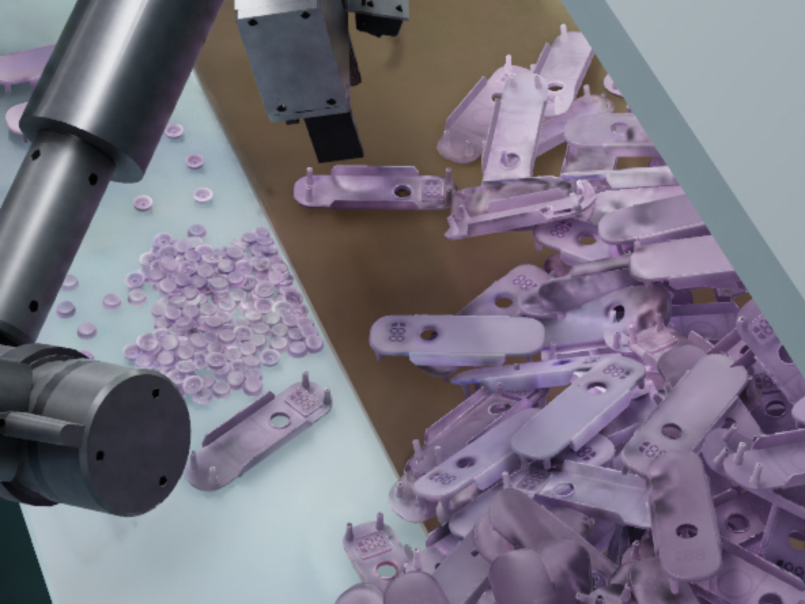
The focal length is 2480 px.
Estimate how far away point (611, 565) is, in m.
1.192
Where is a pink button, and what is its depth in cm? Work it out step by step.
Position in the image: (180, 290)
Edge pixels: (122, 354), (292, 275)
Apparent span = sqrt((292 - 122)^2 + (354 - 275)^2) = 187 px
Physical span ≈ 10.9 cm
Depth = focal length * physical span / apparent span = 2480 * 10.9 / 187 = 144.6 cm
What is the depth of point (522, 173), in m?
1.466
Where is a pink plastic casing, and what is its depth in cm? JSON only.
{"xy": [367, 188], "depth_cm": 146.4}
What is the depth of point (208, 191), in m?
1.463
